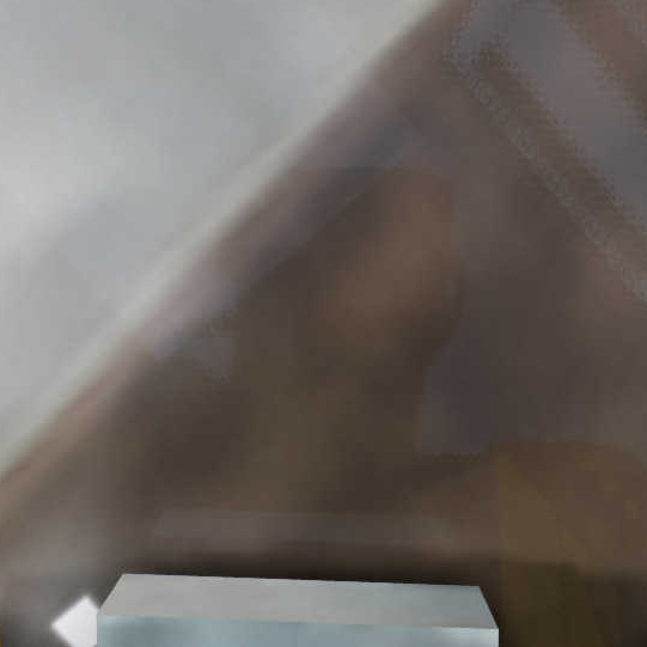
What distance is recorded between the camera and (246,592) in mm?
83

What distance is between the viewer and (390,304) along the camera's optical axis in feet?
0.297

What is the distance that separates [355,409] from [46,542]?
4.2 cm

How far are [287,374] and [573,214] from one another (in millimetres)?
39

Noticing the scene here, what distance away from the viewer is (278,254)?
90mm

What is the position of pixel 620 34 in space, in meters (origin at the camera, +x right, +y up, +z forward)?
(0.034, 0.033, 0.088)

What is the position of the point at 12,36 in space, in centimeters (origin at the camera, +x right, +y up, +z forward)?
(-3.6, 3.3, 8.8)

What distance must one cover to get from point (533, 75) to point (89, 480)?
7.2cm

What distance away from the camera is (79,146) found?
0.293 feet

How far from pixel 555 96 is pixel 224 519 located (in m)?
0.064

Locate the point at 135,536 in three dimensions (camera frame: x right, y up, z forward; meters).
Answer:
(-0.023, -0.026, 0.093)

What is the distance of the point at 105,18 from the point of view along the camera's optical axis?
8.8 cm

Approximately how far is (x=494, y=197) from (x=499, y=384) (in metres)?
0.022

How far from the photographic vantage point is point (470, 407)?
0.300 feet

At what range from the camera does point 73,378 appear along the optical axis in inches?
3.61

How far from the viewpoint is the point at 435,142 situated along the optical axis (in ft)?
0.292

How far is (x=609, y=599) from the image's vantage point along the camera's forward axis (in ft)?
0.306
